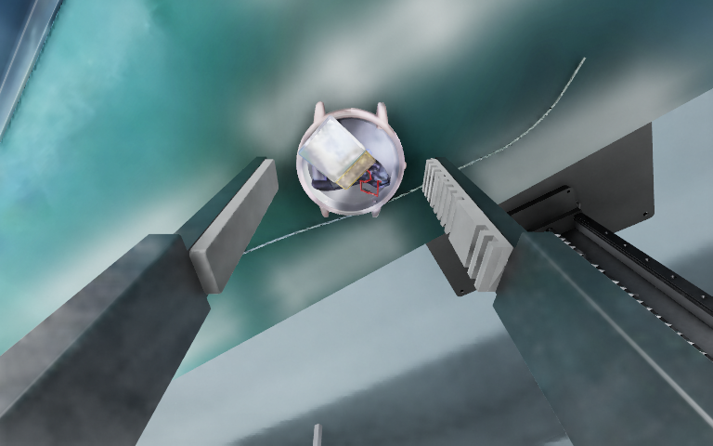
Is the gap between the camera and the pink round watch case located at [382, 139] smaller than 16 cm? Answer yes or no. yes
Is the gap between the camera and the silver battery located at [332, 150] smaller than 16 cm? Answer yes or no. yes
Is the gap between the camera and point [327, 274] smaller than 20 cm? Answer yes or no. yes
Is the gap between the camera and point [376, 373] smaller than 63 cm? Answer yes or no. no
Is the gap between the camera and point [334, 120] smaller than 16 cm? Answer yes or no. yes
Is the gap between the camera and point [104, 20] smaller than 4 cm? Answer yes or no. no
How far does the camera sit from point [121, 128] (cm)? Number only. 10.5
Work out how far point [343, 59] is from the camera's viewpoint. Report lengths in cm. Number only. 9.5
